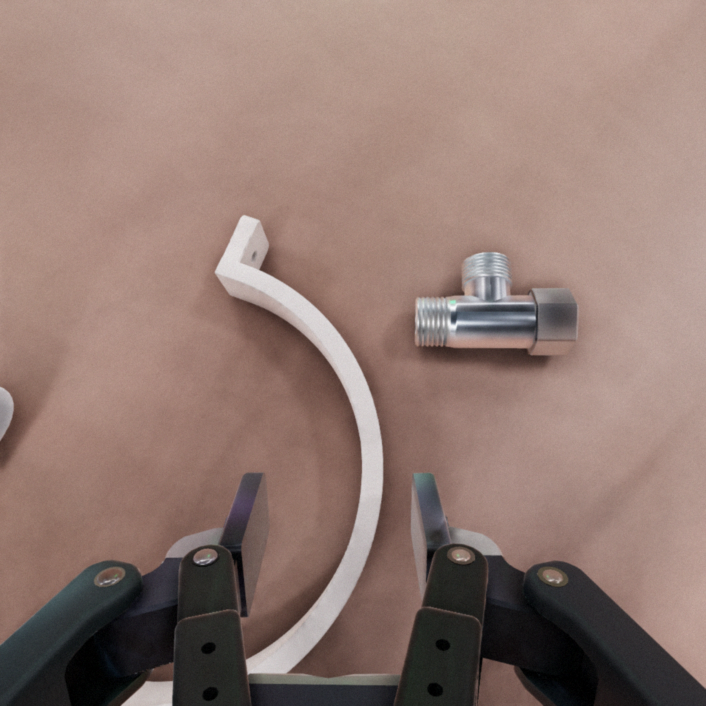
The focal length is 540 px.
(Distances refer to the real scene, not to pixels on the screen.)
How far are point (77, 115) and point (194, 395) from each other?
0.15 metres

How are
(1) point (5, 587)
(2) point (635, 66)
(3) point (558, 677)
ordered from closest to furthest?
(3) point (558, 677), (1) point (5, 587), (2) point (635, 66)

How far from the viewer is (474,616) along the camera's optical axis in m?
0.10

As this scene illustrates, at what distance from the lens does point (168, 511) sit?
0.671ft

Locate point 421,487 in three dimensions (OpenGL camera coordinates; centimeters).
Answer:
(2.0, -3.8, -15.4)

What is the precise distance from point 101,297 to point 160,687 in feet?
0.49

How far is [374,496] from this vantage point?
18.1 centimetres

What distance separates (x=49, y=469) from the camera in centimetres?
21.0

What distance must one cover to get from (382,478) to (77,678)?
0.329 ft

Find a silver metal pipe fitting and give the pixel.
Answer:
(461, 325)

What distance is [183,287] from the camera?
0.23 m

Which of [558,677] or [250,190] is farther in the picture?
[250,190]

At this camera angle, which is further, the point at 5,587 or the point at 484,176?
the point at 484,176

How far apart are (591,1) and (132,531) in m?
0.32

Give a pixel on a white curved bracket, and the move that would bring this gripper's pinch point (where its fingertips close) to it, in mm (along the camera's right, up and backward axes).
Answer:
(270, 291), offset (-25, 67, -32)

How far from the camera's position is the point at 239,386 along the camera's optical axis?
0.22 meters

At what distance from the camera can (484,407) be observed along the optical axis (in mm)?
212

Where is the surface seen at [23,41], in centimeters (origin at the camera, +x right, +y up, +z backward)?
(-16.2, 15.2, -26.3)

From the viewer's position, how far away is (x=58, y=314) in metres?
0.23
